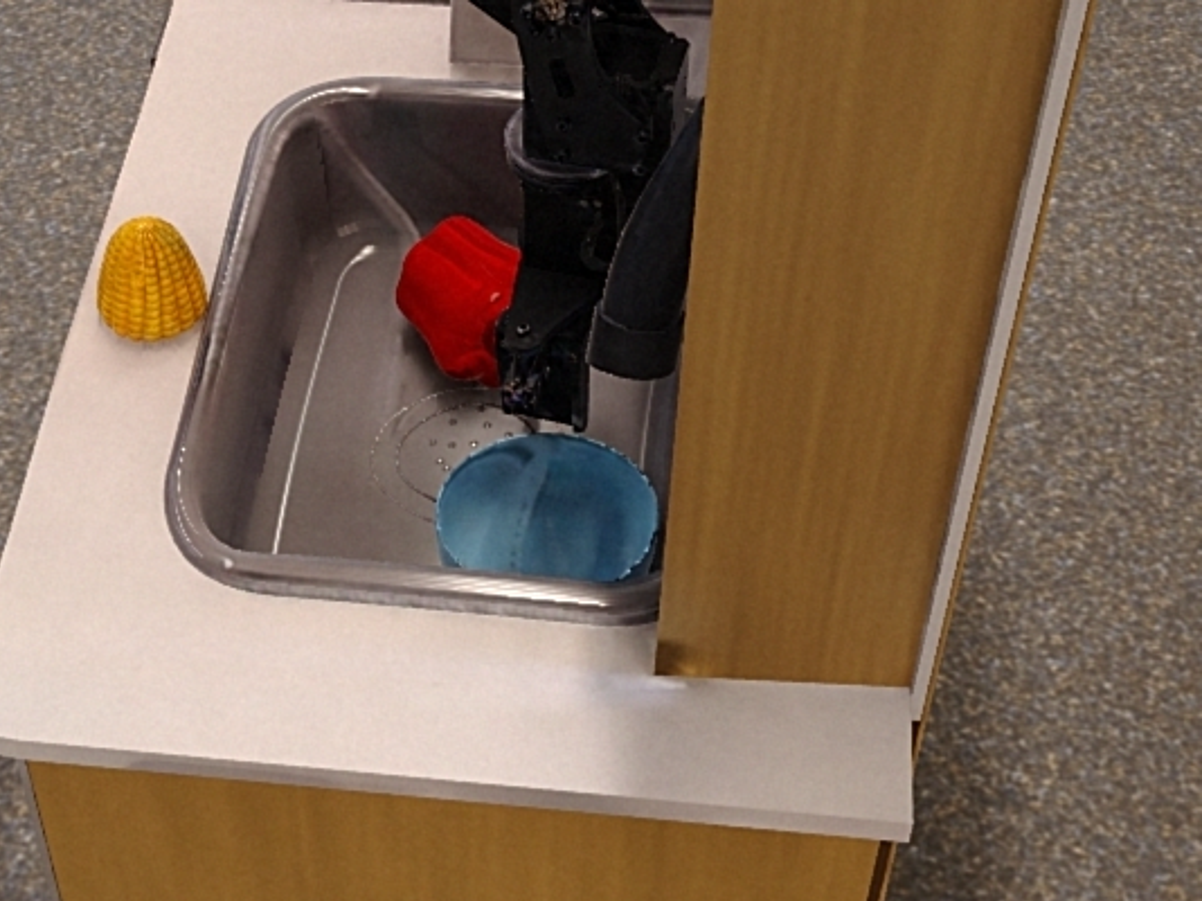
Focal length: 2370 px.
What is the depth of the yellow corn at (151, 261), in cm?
85.3
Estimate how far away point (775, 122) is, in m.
0.572
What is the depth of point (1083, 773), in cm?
137.6
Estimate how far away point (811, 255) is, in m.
0.603
